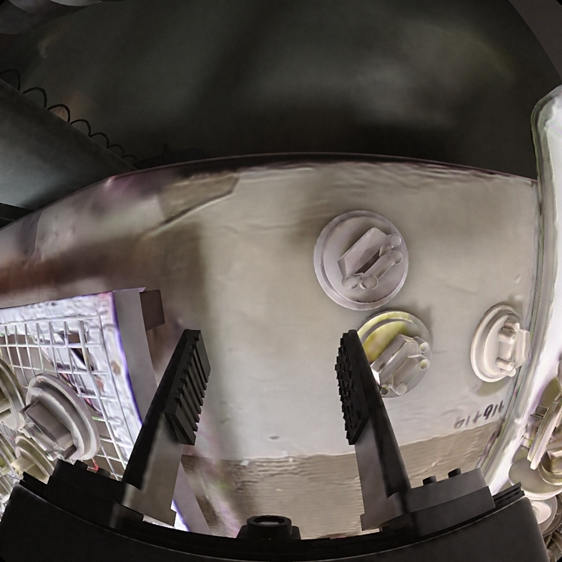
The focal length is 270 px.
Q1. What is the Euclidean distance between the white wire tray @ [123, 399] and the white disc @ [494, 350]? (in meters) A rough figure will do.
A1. About 0.26 m

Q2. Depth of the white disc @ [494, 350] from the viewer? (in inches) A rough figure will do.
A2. About 7 in

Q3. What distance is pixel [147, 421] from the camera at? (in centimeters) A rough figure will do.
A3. About 7 cm

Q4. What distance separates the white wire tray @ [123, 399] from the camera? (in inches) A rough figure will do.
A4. About 5 in

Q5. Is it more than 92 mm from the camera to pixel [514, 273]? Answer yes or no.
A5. Yes

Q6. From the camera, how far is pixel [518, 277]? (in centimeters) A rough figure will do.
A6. About 18 cm

